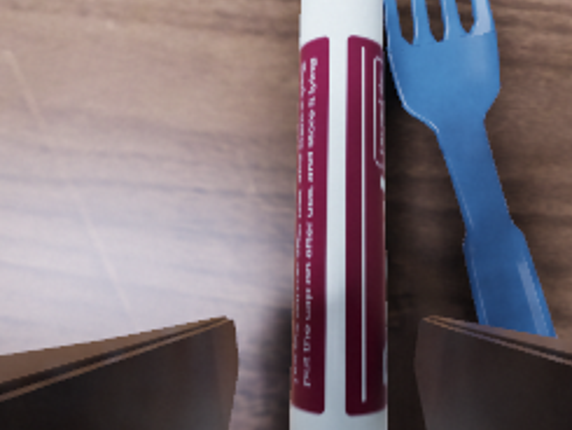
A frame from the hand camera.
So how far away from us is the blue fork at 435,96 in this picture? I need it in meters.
0.102 m.
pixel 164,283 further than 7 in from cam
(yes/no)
No.
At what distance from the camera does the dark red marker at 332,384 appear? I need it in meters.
0.085 m.
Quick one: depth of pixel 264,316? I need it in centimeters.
10.4 cm.
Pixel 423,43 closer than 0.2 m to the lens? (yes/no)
Yes.
